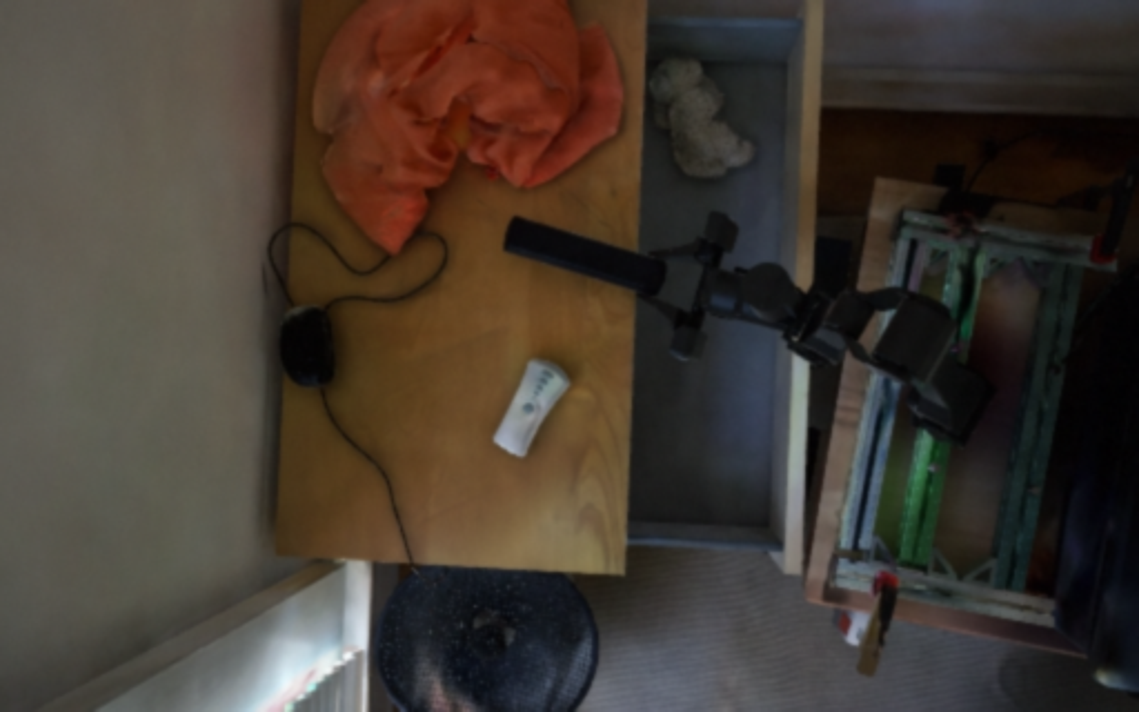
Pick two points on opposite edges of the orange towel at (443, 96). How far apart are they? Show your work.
Physical size ~ 38.0 cm
Edge pixels: (322, 156), (577, 31)
Size in the image = sqrt((577 - 322)**2 + (156 - 31)**2) = 284 px
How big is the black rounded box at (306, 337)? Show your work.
Physical size ~ 10.8 cm
Edge pixels: (306, 305), (306, 386)
Size in the image = 386 - 305 = 81 px
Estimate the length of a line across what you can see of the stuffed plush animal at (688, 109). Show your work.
Physical size ~ 19.1 cm
Edge pixels: (660, 64), (727, 173)
Size in the image = sqrt((727 - 660)**2 + (173 - 64)**2) = 128 px
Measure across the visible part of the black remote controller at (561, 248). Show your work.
Physical size ~ 21.3 cm
Edge pixels: (505, 232), (664, 280)
Size in the image = sqrt((664 - 505)**2 + (280 - 232)**2) = 166 px
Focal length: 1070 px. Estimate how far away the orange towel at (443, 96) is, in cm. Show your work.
Depth = focal length * physical size / size in the image = 1070 * 38.0 / 284 = 143.2 cm
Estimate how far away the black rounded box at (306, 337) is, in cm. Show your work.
Depth = focal length * physical size / size in the image = 1070 * 10.8 / 81 = 142.7 cm
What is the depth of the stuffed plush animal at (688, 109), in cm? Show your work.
Depth = focal length * physical size / size in the image = 1070 * 19.1 / 128 = 159.7 cm
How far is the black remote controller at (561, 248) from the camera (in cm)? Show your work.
Depth = focal length * physical size / size in the image = 1070 * 21.3 / 166 = 137.3 cm
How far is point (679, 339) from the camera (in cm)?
132.1
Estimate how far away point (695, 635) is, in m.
2.156
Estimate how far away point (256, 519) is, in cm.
144.8
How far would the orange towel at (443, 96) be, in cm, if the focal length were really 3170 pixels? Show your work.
Depth = focal length * physical size / size in the image = 3170 * 38.0 / 284 = 424.2 cm
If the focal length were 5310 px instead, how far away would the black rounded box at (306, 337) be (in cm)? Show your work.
Depth = focal length * physical size / size in the image = 5310 * 10.8 / 81 = 708.0 cm
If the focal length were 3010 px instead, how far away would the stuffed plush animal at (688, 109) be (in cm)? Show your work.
Depth = focal length * physical size / size in the image = 3010 * 19.1 / 128 = 449.1 cm
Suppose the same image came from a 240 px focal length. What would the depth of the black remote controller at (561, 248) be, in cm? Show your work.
Depth = focal length * physical size / size in the image = 240 * 21.3 / 166 = 30.8 cm
